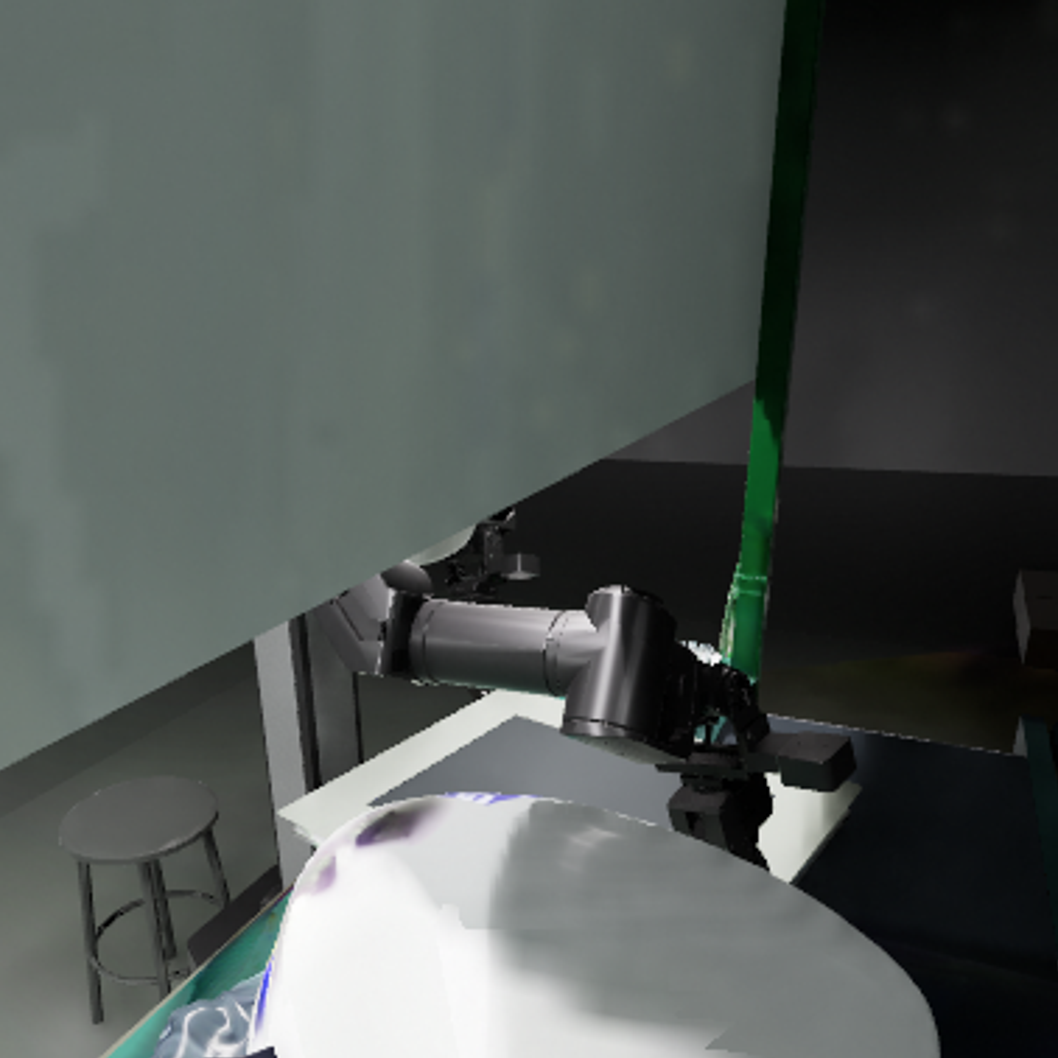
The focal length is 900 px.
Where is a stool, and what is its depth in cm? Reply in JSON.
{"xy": [135, 807], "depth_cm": 171.0}
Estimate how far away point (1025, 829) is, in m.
1.083
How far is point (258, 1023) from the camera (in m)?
0.549
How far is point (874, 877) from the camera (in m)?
1.010
